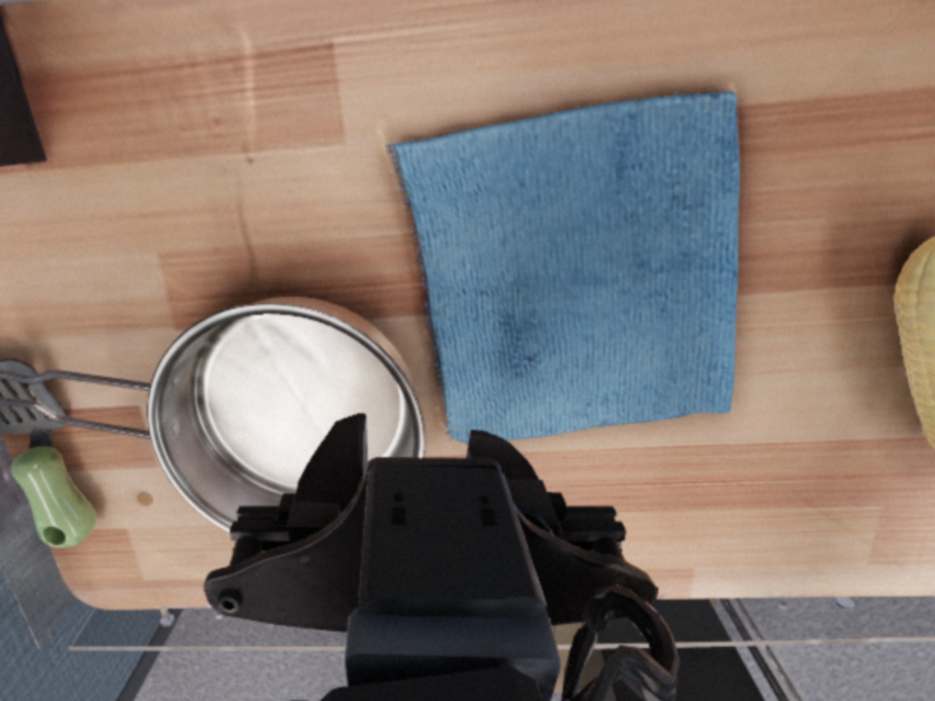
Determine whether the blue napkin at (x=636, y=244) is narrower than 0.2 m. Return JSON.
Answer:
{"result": true}
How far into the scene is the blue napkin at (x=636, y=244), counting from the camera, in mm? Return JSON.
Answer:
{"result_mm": 194}
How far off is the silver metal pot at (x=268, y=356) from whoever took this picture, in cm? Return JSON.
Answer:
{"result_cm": 22.5}
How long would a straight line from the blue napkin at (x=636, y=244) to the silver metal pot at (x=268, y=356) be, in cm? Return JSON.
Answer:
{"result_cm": 13.7}
